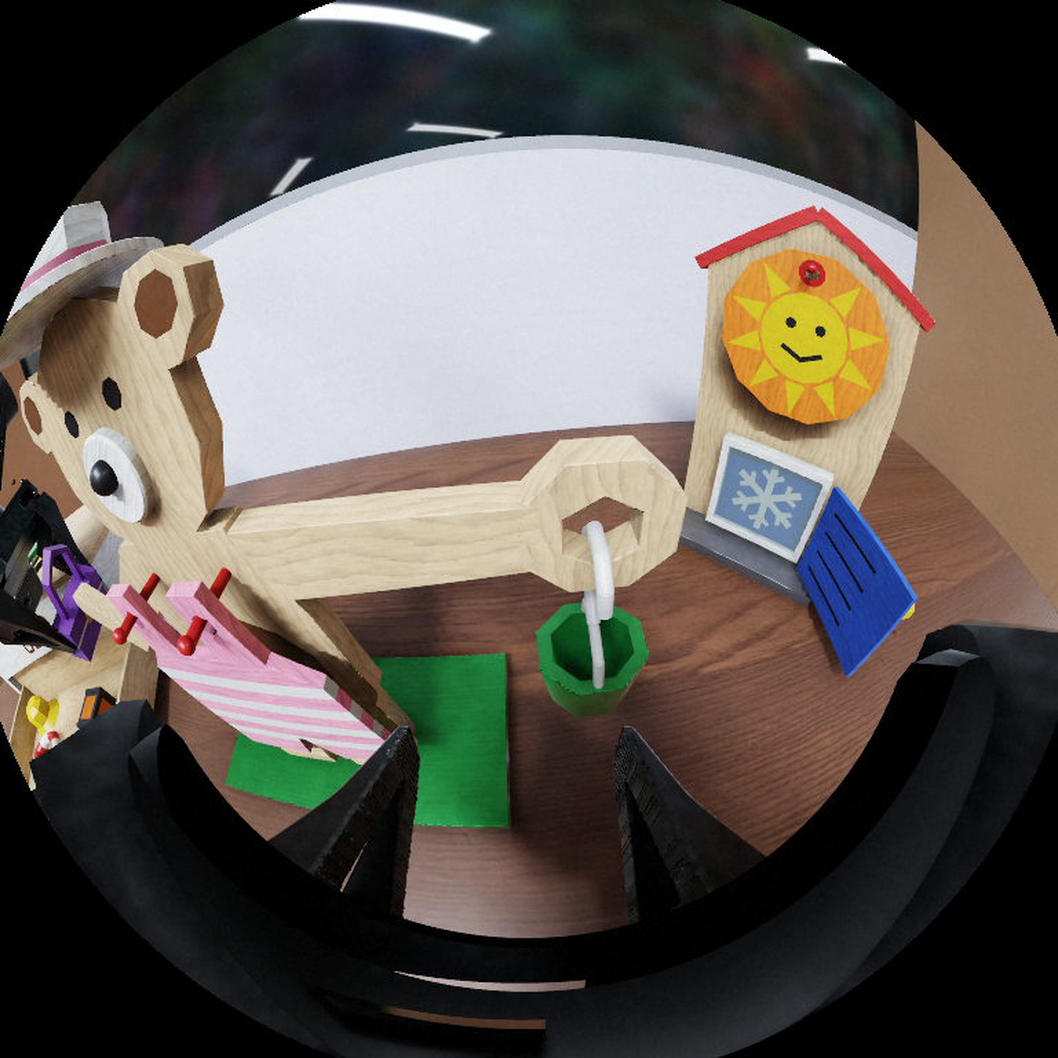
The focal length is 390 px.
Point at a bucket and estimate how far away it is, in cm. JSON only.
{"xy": [569, 649], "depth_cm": 16.6}
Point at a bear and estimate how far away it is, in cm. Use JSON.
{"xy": [135, 340], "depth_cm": 5.1}
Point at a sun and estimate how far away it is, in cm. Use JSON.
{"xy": [801, 332], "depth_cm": 17.6}
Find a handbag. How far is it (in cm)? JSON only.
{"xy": [91, 572], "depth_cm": 15.0}
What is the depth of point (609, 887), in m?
0.137
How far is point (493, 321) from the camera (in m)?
0.403
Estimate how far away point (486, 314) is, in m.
0.397
